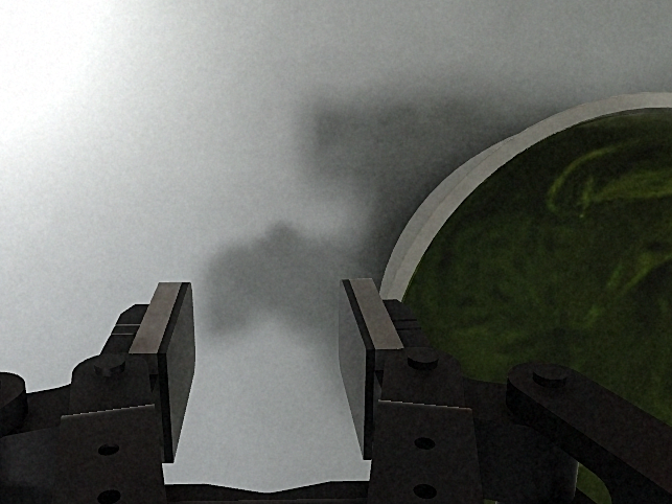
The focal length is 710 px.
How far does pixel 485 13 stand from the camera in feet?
0.870

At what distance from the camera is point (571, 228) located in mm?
286

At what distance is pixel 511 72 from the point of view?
27.5 centimetres

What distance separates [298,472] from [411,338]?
0.186 m

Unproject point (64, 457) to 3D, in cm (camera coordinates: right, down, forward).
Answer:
(-3.2, 2.4, 8.1)

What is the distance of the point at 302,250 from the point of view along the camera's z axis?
275 millimetres

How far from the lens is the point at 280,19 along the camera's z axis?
0.247 metres

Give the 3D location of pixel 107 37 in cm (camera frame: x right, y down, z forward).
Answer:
(-7.8, -7.3, 23.4)

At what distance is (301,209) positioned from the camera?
27.0 centimetres

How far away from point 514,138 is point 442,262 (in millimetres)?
78

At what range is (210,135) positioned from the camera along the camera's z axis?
0.829ft

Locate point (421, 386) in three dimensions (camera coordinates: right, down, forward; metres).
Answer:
(0.013, 0.020, 0.110)

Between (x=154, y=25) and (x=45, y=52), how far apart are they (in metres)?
0.038

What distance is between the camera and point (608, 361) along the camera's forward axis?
12.09 inches

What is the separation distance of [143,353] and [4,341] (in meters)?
0.165

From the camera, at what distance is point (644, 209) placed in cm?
28.8

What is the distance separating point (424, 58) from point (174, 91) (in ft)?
0.304

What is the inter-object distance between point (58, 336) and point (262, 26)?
13.7 cm
